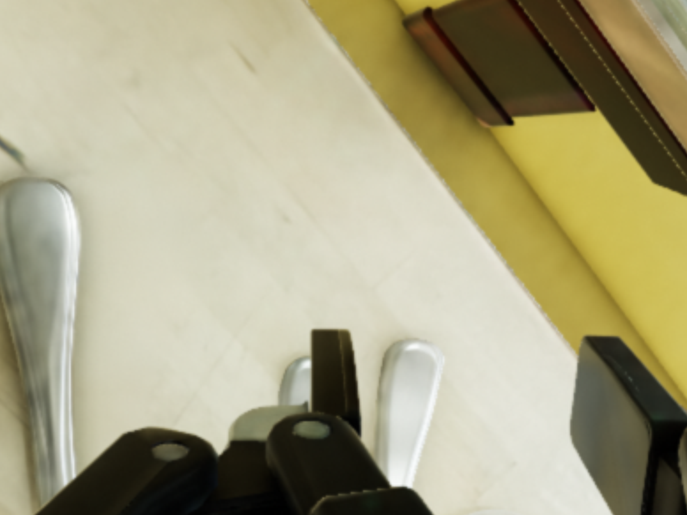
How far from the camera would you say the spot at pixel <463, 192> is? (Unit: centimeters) 57.3 cm
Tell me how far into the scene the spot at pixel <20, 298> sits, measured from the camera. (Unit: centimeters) 28.1 cm
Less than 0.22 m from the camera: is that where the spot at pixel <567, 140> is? no
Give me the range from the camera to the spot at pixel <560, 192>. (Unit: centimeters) 55.6 cm
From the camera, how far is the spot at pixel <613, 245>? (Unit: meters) 0.550 m
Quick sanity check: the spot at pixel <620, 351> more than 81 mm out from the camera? yes
